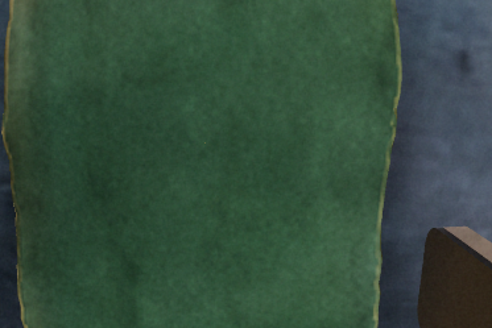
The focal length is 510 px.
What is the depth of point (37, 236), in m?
0.085
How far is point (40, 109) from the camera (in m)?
0.082
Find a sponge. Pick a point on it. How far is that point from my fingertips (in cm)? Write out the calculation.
Where the fingertips would meet: at (206, 270), depth: about 9.9 cm
Sponge: at (259, 169), depth: about 8.3 cm
Ahead = object depth - fingertip depth = 8.3 - 9.9 = -1.6 cm
Right of the fingertips: about 0.9 cm
Down from the fingertips: about -2.1 cm
Total distance = sqrt(ahead^2 + right^2 + down^2) = sqrt((-1.6)^2 + 0.9^2 + (-2.1)^2) = 2.8 cm
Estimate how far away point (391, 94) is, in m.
0.082
